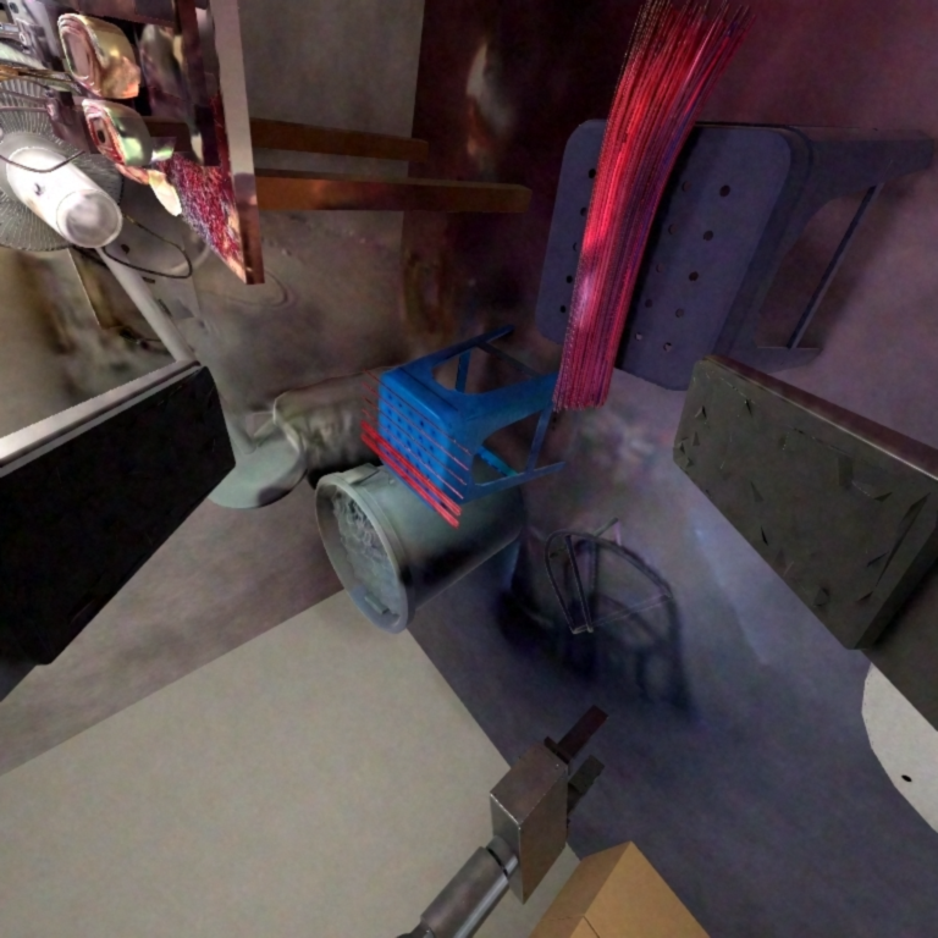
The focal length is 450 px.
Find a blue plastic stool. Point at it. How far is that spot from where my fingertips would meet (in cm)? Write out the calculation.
Where the fingertips would meet: pixel (454, 414), depth ≈ 9.3 cm
Blue plastic stool: pixel (524, 397), depth ≈ 103.4 cm
Forward = object depth - fingertip depth = 103.4 - 9.3 = 94.1 cm
Right of the fingertips ≈ 13.2 cm
Down from the fingertips ≈ -15.5 cm
Straight-line distance = √(forward² + right² + down²) = √(94.1² + 13.2² + (-15.5)²) = 96.3 cm
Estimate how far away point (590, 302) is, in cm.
57.4
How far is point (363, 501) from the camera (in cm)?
119.0
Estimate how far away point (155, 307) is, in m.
1.022
